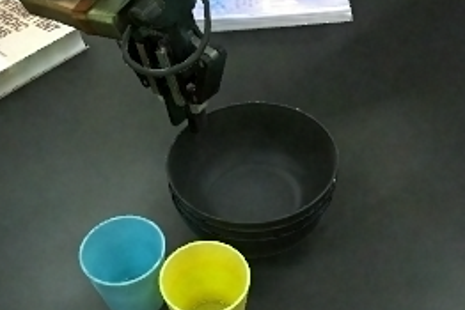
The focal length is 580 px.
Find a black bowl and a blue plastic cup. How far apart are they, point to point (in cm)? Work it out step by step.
Black bowl: pixel (268, 170), depth ≈ 63.9 cm
Blue plastic cup: pixel (128, 273), depth ≈ 58.5 cm
Gap in the image plane ≈ 18.2 cm
Depth gap = 63.9 − 58.5 = 5.4 cm
Total distance = √(gap in the image plane² + depth gap²) = √(18.2² + 5.4²) = 19.0 cm
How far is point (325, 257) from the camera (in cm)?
59.2
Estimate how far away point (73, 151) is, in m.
0.73
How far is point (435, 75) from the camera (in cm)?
78.2
